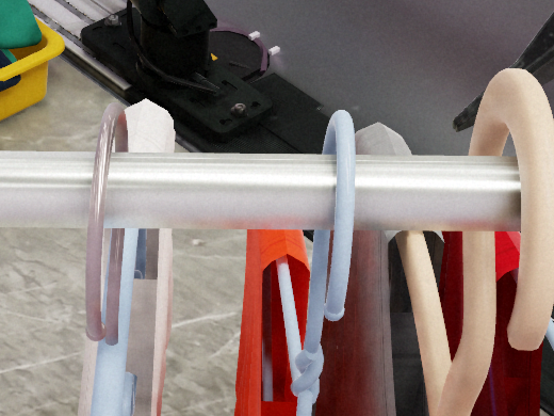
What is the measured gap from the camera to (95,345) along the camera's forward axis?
1.310 ft

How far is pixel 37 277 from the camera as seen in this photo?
100.2cm

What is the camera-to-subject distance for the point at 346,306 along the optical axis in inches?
20.24

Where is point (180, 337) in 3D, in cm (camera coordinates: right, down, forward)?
(-7.3, 9.8, 96.8)

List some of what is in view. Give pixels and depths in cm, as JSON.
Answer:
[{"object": "wooden hanger", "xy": [444, 380], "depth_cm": 36.7}]

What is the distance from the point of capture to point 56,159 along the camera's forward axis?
0.279m

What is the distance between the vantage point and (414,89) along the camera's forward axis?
121.5 cm

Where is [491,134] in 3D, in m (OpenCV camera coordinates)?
(0.053, -0.018, 0.319)

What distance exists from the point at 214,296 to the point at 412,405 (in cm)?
54.1

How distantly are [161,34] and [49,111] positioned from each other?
0.410 feet

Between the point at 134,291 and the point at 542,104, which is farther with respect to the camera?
the point at 134,291

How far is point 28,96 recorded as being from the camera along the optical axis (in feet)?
3.741

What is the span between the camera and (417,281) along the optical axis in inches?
15.91

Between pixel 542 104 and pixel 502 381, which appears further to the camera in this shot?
pixel 502 381

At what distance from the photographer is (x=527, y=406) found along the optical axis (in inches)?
18.53

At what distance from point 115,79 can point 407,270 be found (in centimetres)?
80.8

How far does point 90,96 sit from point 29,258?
0.701 feet

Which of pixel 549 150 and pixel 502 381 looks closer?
pixel 549 150
